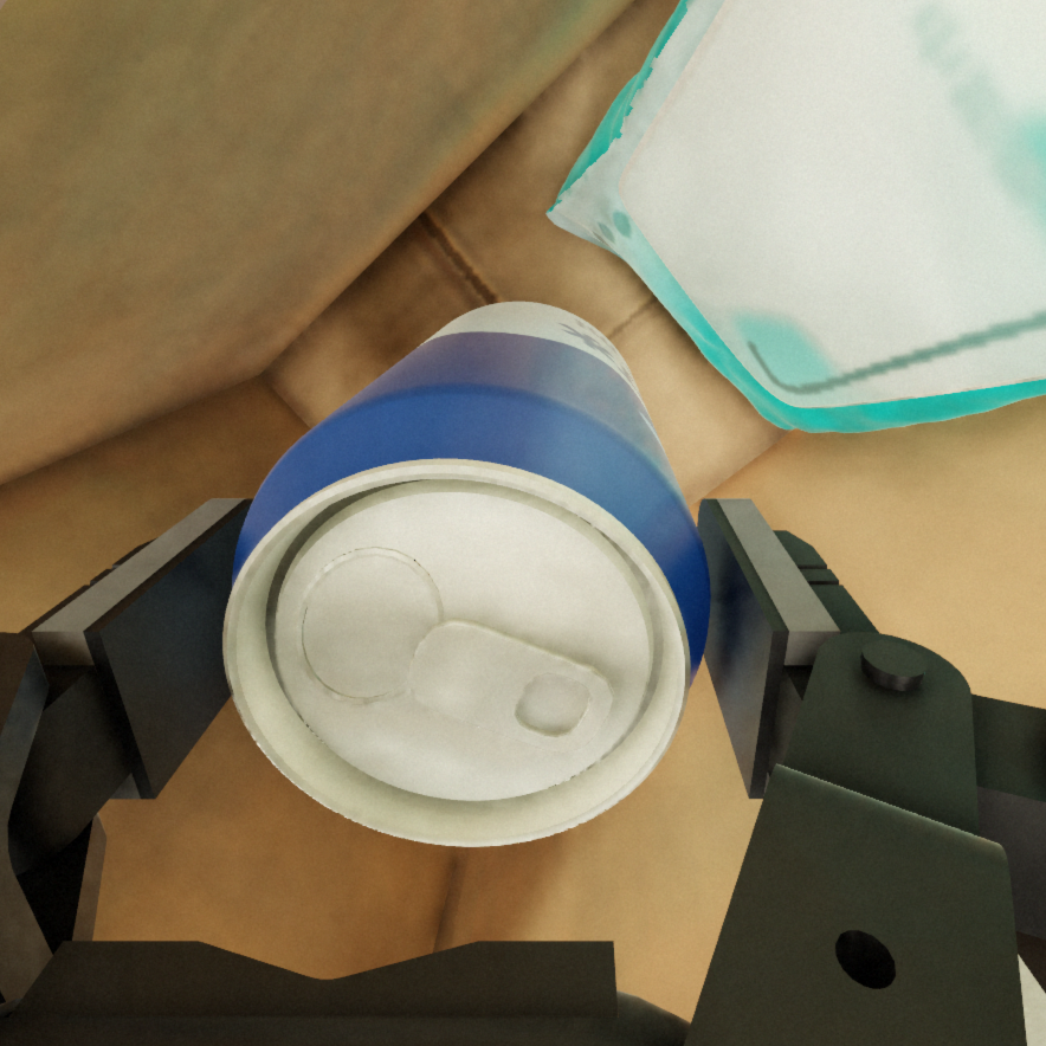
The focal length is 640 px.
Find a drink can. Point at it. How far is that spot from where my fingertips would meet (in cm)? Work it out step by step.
Where the fingertips would meet: at (486, 556), depth ≈ 10.0 cm
Drink can: at (445, 509), depth ≈ 7.0 cm
Forward = object depth - fingertip depth = 7.0 - 10.0 = -3.0 cm
Right of the fingertips ≈ -0.1 cm
Down from the fingertips ≈ -0.8 cm
Straight-line distance = √(forward² + right² + down²) = √((-3.0)² + (-0.1)² + (-0.8)²) = 3.1 cm
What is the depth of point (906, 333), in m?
0.097
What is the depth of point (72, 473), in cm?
12.7
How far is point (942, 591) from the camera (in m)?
0.119
